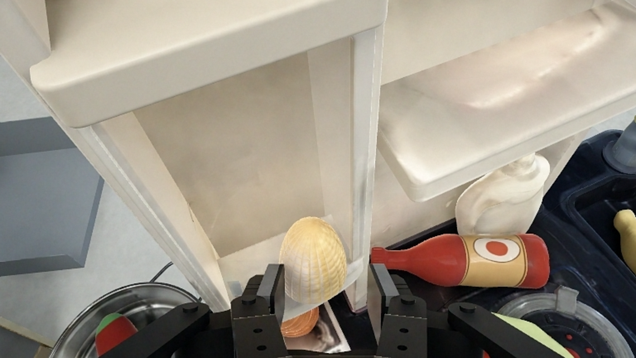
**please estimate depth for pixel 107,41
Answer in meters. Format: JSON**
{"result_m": 0.084}

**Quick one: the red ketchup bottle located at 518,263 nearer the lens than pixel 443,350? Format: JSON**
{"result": false}

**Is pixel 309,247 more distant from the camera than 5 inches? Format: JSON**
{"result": true}

